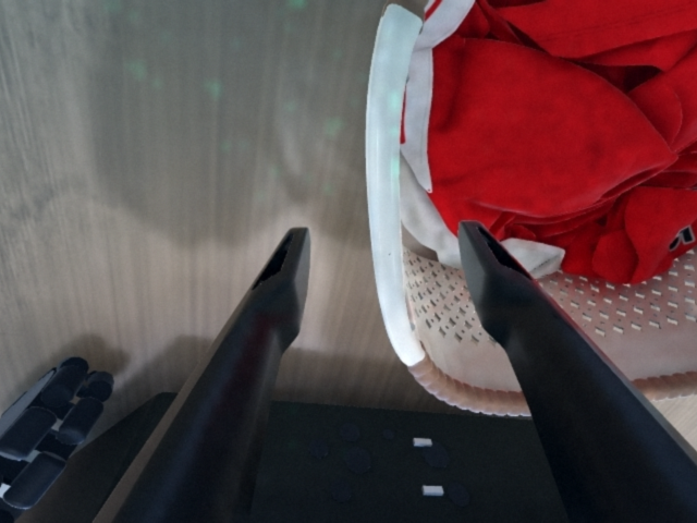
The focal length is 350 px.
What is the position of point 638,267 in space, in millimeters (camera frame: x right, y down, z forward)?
(197, 4, 229)

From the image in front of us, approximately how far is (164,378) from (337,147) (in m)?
0.277

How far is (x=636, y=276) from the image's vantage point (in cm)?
23.0

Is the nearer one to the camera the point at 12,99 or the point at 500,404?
the point at 500,404

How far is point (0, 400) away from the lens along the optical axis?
346 millimetres

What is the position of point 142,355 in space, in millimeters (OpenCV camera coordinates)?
(-191, 87, 330)

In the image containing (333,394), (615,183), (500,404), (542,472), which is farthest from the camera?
(333,394)

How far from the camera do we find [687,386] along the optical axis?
6.88 inches

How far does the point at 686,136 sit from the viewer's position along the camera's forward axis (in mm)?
191

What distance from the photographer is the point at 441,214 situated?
206 mm

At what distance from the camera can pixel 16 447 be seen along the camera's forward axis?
234mm

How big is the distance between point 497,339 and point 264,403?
0.049 meters

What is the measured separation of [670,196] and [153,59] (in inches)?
13.22

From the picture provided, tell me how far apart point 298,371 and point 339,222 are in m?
0.166

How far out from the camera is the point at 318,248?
0.285 m

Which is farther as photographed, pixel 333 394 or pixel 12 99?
pixel 333 394

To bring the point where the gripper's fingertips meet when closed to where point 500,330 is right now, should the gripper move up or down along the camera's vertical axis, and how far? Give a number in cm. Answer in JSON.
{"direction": "down", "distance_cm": 2.3}

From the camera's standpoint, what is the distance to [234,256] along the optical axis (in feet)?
0.933

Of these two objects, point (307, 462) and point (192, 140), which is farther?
point (307, 462)

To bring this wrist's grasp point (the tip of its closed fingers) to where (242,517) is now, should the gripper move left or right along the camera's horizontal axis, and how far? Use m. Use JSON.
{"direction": "left", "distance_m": 0.025}

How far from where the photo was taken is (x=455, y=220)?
212 millimetres

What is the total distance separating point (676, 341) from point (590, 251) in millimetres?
77

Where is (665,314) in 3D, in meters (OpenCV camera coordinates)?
(0.205, 0.034, 0.218)

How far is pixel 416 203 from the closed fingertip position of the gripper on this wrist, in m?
0.130

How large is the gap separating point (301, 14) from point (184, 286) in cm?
21.7

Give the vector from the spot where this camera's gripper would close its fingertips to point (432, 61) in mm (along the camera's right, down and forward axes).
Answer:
(34, -95, 83)

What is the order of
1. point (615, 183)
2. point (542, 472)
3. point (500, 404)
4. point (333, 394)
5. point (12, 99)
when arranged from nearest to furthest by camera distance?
point (500, 404)
point (615, 183)
point (12, 99)
point (542, 472)
point (333, 394)
